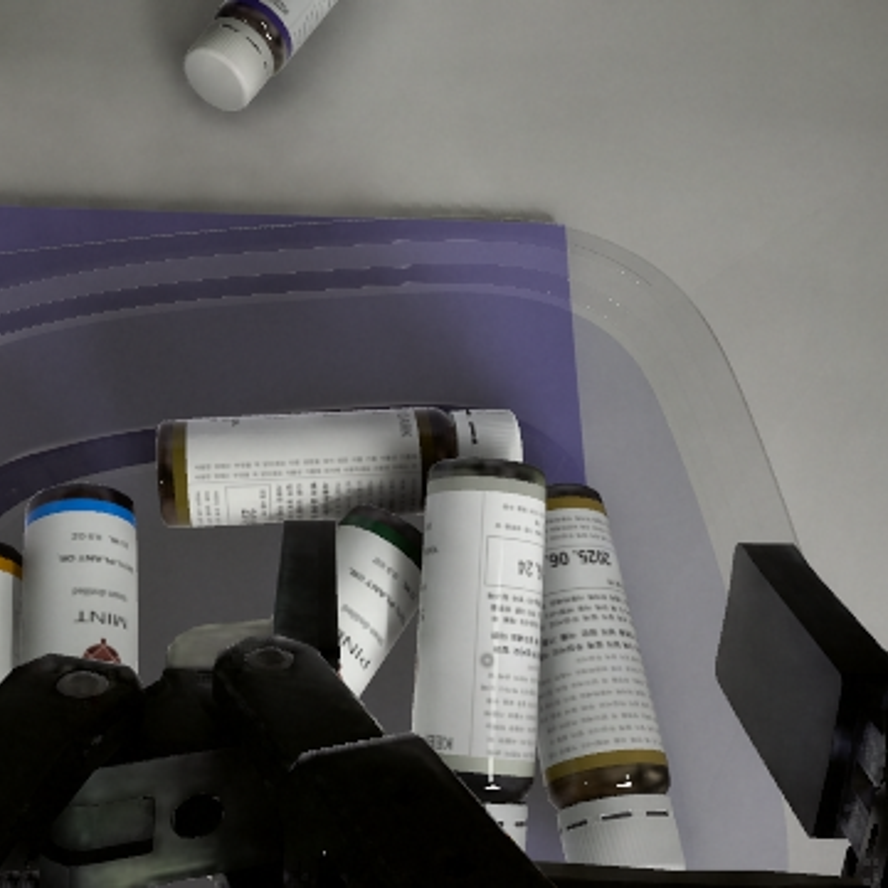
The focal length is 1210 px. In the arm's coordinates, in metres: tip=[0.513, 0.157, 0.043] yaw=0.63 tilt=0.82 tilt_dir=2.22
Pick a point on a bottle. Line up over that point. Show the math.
Bottle: at (504, 573)
Spot straight below the gripper: (468, 699)
Offset right in the picture: about 0.006 m
Offset up in the picture: about 0.022 m
Picture right, in the arm's axes = (cos(yaw), sin(yaw)) = (cos(0.63), sin(0.63)) = (0.808, 0.589)
Picture up, in the arm's axes = (-sin(yaw), cos(yaw)) = (-0.589, 0.808)
Move = offset right * picture right + offset up * picture up = 0.006 * (0.808, 0.589) + 0.022 * (-0.589, 0.808) = (-0.008, 0.021) m
New position = tip + move = (0.513, 0.157) + (-0.008, 0.021) = (0.505, 0.178) m
Length of the move = sqrt((-0.008)^2 + 0.021^2) = 0.022 m
Already lined up (within 0.02 m)? 0.022 >= 0.02, so no
